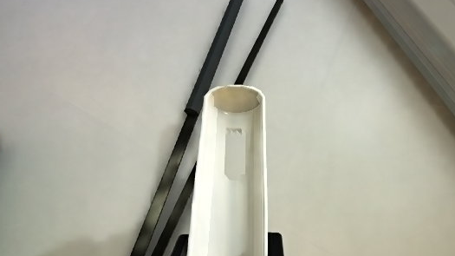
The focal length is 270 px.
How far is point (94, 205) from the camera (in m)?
0.214
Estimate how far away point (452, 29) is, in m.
0.229
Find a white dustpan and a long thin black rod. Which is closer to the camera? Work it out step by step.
White dustpan: at (217, 239), depth ≈ 11.8 cm
Long thin black rod: at (172, 172), depth ≈ 22.0 cm
Comparison: 11.8 < 22.0
Answer: white dustpan
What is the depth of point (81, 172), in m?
0.226
